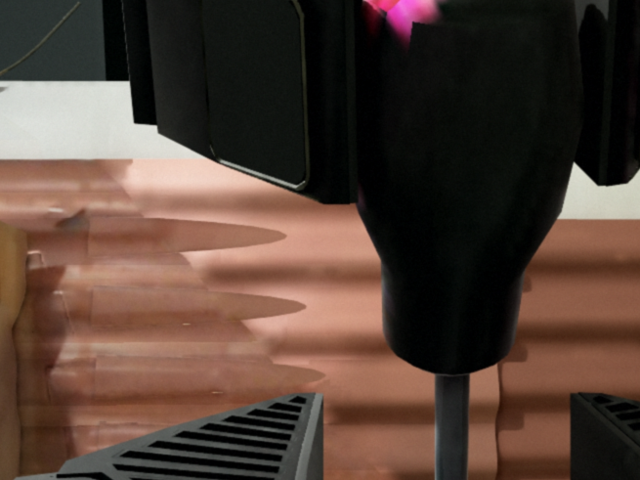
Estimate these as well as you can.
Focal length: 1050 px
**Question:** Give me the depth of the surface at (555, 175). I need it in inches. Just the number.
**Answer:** 5

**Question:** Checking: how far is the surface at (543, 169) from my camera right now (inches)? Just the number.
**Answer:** 5

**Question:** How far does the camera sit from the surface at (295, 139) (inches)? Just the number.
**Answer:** 5

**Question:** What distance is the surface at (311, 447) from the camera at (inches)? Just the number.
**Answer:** 5

